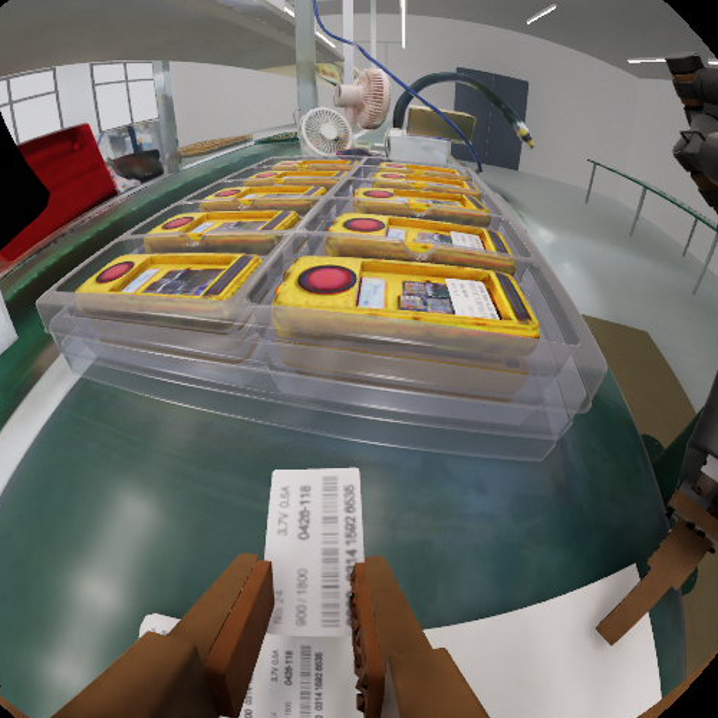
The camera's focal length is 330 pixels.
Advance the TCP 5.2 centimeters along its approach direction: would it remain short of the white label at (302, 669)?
No.

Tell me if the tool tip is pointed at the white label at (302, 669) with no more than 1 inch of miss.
No.

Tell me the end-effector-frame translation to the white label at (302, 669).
Left by 0.8 centimeters; down by 6.7 centimeters; forward by 3.7 centimeters.

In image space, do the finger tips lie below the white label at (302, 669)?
No.

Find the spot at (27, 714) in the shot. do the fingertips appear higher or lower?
Higher.

